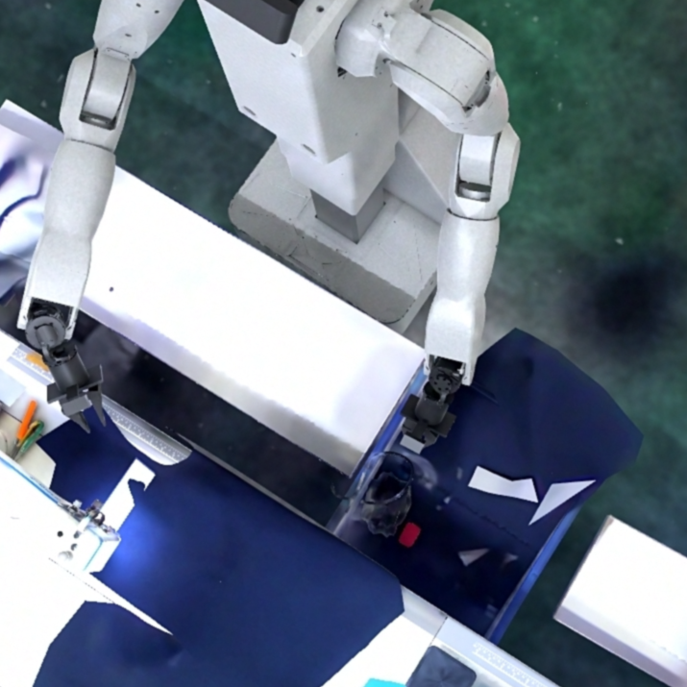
the sewing machine at (12, 491) depth from viewpoint (m) = 1.85
direct distance the point at (437, 221)–the large navy fabric panel at (230, 581) (m) = 1.01
the blue crate at (525, 581) range from camera (m) = 2.25
the large navy fabric panel at (230, 581) z distance from camera (m) = 2.02
